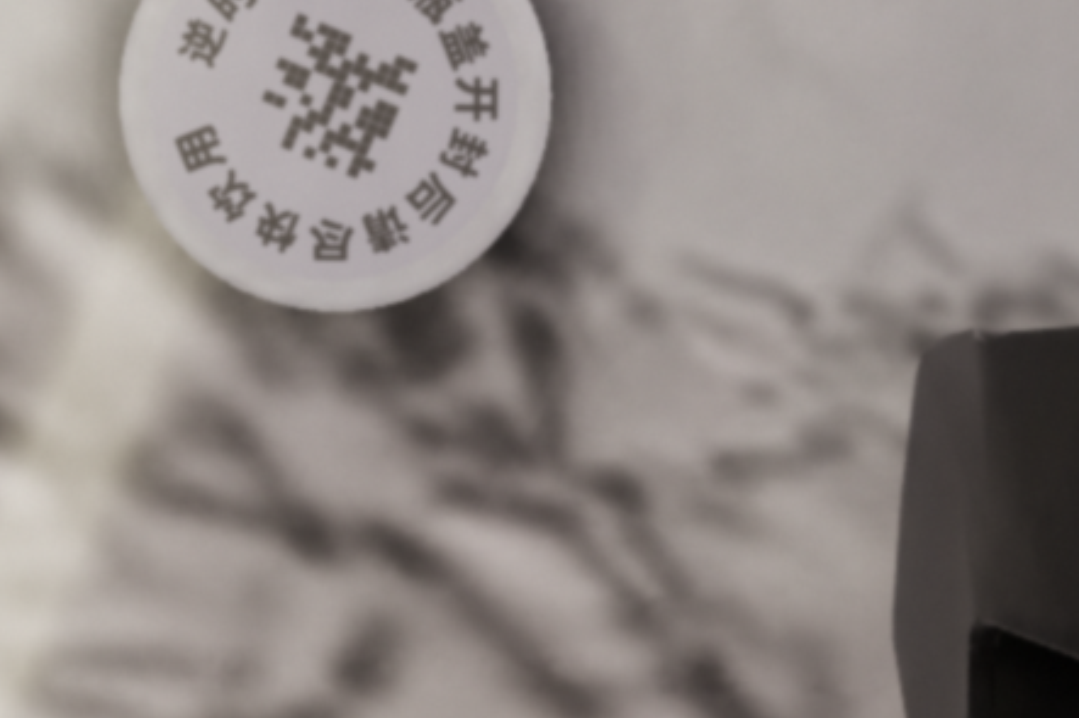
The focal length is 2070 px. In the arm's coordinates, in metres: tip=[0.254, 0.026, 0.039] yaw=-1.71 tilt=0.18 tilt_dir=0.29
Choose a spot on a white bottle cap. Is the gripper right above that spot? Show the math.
White bottle cap: at (266, 139)
Spot straight below the gripper: (328, 327)
Error right in the image ≈ -0.003 m
Error up in the image ≈ 0.015 m
Image right, in the arm's axes = (cos(yaw), sin(yaw)) = (cos(-1.71), sin(-1.71)) = (-0.139, -0.990)
Image up, in the arm's axes = (-sin(yaw), cos(yaw)) = (0.990, -0.139)
Move = error right × image right + error up × image up = -0.003 × (-0.139, -0.990) + 0.015 × (0.990, -0.139) = (0.015, 0.001) m
Goal = tip + move = (0.254, 0.026) + (0.015, 0.001) = (0.269, 0.027) m
Length of the move = √(0.015² + 0.001²) = 0.015 m
Lined up (within 0.02 m)? 0.015 < 0.02, so yes
